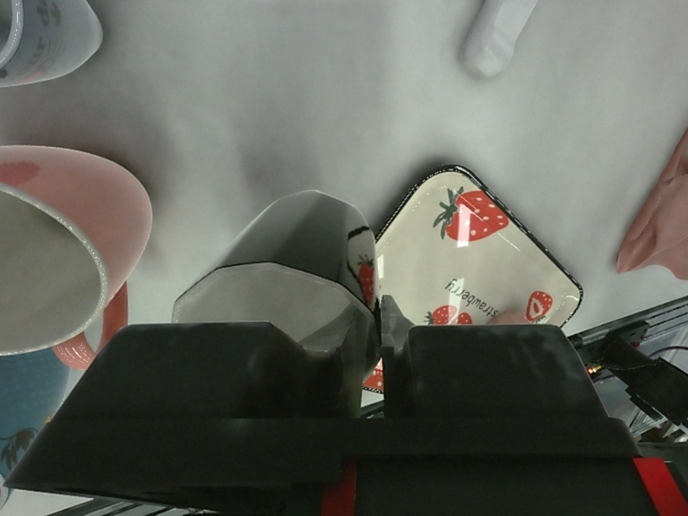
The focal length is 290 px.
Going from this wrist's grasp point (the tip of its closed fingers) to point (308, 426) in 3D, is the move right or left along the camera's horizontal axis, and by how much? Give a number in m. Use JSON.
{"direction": "left", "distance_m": 0.019}

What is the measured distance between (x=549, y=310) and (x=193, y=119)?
0.478m

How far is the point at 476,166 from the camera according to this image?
26.9 centimetres

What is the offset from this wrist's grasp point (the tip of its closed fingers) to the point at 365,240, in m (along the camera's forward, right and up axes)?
(0.016, -0.002, 0.027)

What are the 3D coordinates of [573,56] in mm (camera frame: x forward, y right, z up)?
(238, 216, 187)

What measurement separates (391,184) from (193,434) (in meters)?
0.254

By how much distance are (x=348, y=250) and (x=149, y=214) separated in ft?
0.476

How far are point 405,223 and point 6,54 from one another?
0.238 m

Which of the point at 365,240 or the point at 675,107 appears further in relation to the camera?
the point at 675,107

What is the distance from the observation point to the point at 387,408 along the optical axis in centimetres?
6.4

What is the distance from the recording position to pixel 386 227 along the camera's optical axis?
10.16 inches

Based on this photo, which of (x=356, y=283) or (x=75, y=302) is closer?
(x=356, y=283)

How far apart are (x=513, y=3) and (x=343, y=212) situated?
0.676 ft

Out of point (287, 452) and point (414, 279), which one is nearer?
point (287, 452)

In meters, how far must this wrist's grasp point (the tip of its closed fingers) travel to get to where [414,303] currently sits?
0.198

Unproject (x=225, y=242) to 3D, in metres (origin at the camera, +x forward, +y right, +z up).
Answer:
(0.257, -0.092, 0.013)

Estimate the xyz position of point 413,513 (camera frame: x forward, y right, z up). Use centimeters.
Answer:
(2.4, 0.6, -2.1)

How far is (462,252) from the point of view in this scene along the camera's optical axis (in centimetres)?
30.7

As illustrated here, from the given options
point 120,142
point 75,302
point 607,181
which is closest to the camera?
point 75,302

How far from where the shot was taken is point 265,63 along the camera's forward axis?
20.7cm

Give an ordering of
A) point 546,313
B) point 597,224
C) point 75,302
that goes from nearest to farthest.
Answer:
point 75,302 → point 597,224 → point 546,313

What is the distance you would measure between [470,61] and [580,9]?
0.121 m

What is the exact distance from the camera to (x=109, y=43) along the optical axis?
0.630ft

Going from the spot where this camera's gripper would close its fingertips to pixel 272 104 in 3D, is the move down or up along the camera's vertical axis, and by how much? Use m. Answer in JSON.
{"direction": "up", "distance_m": 0.127}

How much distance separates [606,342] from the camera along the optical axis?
0.463m

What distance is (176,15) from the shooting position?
0.190 meters

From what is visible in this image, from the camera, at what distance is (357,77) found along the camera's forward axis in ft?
0.717
